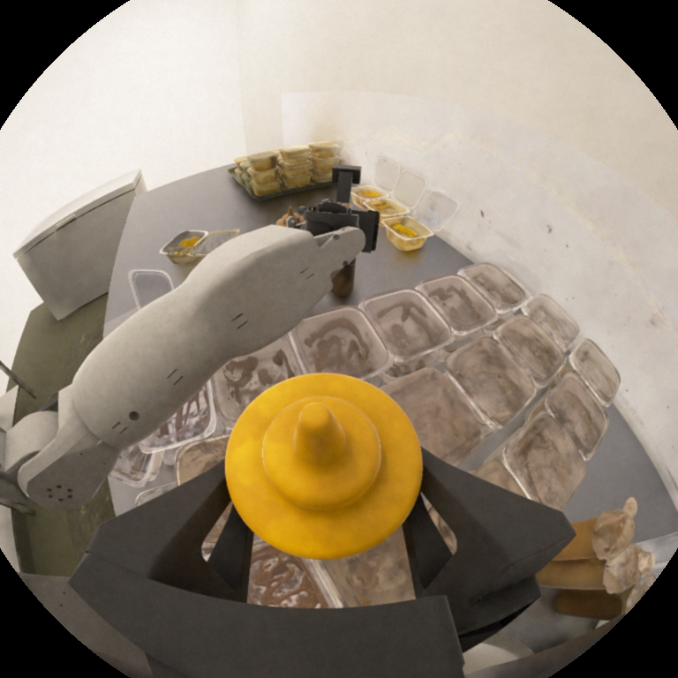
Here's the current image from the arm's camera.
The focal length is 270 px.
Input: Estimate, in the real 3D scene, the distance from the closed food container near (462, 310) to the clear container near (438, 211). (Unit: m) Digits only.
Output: 0.448
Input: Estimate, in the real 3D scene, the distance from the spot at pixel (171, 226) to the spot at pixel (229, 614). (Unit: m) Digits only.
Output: 1.128
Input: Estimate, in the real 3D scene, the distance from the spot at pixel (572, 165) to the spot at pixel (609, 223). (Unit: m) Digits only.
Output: 0.142
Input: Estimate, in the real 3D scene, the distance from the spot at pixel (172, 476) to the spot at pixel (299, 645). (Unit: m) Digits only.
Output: 0.443
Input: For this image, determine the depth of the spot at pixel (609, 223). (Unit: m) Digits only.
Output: 0.323
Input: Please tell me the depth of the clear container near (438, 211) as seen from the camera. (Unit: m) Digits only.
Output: 0.706
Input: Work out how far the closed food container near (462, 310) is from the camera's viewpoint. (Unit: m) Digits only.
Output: 0.412
